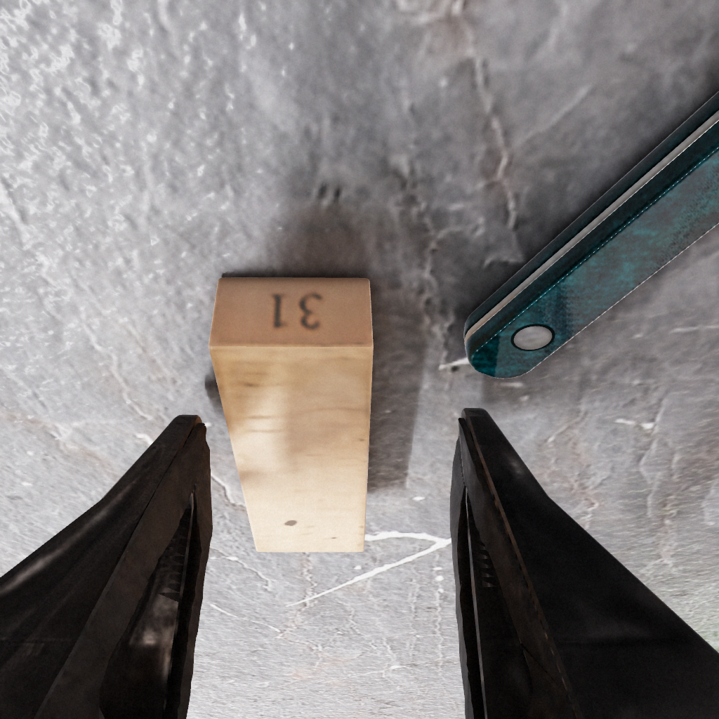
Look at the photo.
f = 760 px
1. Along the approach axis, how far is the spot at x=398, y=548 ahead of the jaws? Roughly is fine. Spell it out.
two centimetres
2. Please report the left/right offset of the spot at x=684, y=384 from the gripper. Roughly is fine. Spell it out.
right: seven centimetres
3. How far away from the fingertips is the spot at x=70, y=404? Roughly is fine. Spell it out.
five centimetres
